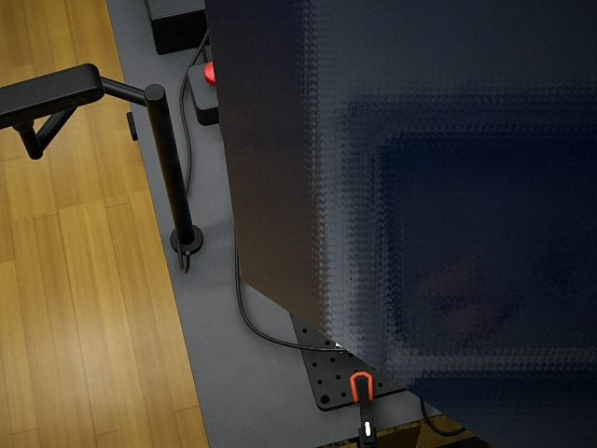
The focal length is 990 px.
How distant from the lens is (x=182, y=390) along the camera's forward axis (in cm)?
216.1

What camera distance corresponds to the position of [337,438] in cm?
129.4

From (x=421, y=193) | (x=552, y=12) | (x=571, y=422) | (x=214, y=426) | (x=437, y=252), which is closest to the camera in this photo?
(x=552, y=12)

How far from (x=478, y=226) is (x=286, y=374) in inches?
36.24

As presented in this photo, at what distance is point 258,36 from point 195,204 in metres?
1.04

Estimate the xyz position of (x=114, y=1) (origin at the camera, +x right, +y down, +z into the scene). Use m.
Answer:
(-0.310, -0.374, 1.665)

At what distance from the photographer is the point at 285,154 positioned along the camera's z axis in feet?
1.67

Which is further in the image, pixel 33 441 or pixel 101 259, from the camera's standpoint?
pixel 101 259

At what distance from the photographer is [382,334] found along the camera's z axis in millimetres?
604

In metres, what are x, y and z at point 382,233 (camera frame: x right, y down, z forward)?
(0.043, 0.005, 0.507)

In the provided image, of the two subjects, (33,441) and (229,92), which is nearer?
(229,92)

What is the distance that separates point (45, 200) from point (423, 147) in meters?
2.10

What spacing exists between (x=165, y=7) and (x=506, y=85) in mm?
1248

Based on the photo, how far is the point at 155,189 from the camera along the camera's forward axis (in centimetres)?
148.3

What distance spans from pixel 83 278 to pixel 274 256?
1755mm

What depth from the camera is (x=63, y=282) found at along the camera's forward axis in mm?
2298

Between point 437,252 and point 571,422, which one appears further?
point 571,422

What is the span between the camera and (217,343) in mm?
1359

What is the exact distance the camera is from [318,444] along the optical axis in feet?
4.23

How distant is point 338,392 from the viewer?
131.1 centimetres

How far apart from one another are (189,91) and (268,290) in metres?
0.94

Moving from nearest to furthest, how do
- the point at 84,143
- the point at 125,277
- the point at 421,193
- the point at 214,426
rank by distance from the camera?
the point at 421,193
the point at 214,426
the point at 125,277
the point at 84,143

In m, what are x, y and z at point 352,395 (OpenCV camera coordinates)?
(0.071, 0.226, 1.309)
